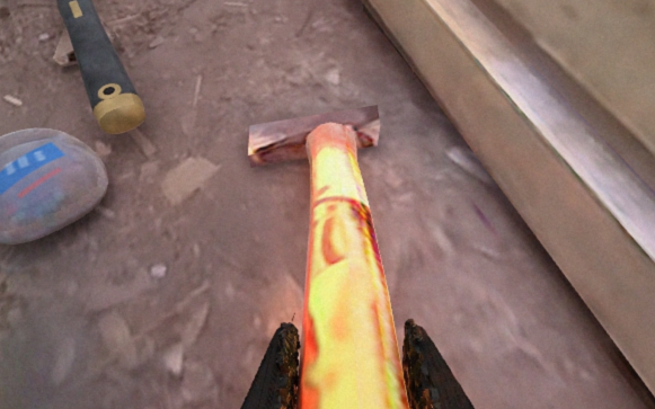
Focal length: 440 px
Distance between the spot at <469, 49> and the spot at <115, 110> please
Report lengths in cm.
Estimated: 21 centimetres.
depth from camera for the spot at <311, 201>
Report lengths in cm.
Close to 20 centimetres.
Is it the spot at <41, 219> or the spot at <333, 161> that's farther from the camera?
The spot at <41, 219>, by depth.
Please verify whether the lens is less than 9 centimetres from the spot at <584, 92>. (yes/no)
no
How far into the scene is the spot at <469, 49>, counting from the camera, in cm?
Somewhere near 22 centimetres.
